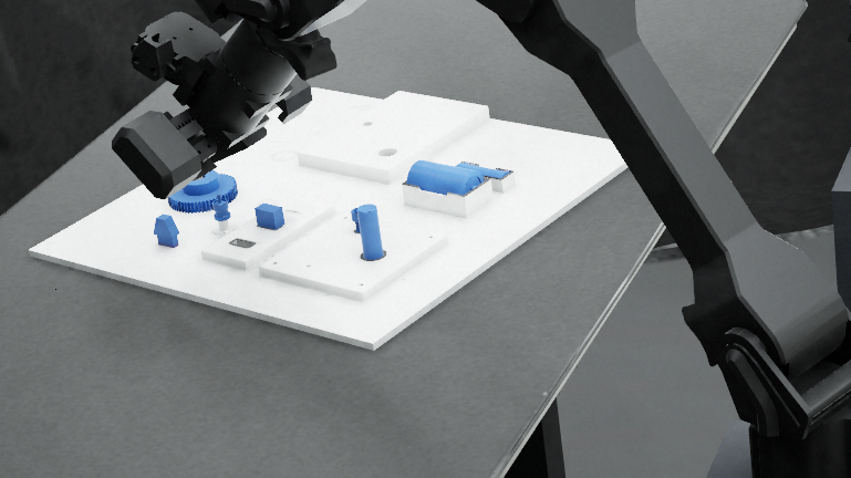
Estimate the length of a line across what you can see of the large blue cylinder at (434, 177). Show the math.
Physical size ≈ 6.1 cm
Opposite edges: (408, 172), (476, 186)
Apparent size = √((476 - 408)² + (186 - 172)²) = 69 px
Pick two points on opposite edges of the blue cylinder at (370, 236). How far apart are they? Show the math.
Physical size ≈ 4.5 cm
Opposite edges: (366, 204), (374, 259)
Apparent size = √((374 - 366)² + (259 - 204)²) = 56 px
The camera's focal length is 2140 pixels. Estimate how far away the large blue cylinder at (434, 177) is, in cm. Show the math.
Depth = focal length · physical size / apparent size = 2140 · 6.1 / 69 = 189.2 cm
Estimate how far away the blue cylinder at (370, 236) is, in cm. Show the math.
Depth = focal length · physical size / apparent size = 2140 · 4.5 / 56 = 172.0 cm
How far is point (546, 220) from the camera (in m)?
1.75
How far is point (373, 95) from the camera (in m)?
2.07
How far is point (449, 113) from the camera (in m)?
1.95
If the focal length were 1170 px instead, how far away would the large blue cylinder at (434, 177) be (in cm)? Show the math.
Depth = focal length · physical size / apparent size = 1170 · 6.1 / 69 = 103.4 cm
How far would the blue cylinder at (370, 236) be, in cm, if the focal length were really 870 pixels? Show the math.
Depth = focal length · physical size / apparent size = 870 · 4.5 / 56 = 69.9 cm
